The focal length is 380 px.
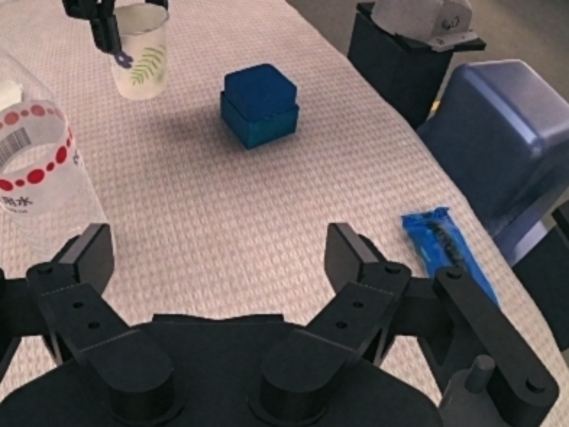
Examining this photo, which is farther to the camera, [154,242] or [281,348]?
[154,242]

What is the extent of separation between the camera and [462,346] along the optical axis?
0.085m

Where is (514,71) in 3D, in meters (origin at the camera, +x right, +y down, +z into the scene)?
(0.396, -0.218, 0.532)

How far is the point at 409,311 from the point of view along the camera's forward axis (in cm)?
10.7

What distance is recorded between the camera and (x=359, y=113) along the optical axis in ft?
1.490

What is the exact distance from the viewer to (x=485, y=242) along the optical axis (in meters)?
0.363

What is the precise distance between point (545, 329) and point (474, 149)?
0.308 metres

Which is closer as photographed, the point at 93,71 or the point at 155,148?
the point at 155,148

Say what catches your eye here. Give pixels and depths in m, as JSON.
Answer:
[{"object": "white paper cup", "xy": [146, 35], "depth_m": 0.284}, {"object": "blue block", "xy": [261, 122], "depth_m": 0.371}, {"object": "clear plastic bottle", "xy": [22, 170], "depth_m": 0.166}]

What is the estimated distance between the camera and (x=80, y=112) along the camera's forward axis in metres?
0.404

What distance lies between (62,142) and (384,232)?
28.3 centimetres

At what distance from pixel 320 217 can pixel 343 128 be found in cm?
13.3

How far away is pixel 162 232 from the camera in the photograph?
326 mm

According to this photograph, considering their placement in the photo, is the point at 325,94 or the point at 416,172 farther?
the point at 325,94

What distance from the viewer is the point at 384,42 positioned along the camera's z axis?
0.600 m

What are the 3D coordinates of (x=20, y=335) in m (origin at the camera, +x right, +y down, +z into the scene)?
(-0.075, 0.038, 0.089)

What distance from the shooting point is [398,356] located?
288 millimetres

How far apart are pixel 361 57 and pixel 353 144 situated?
1.128 feet
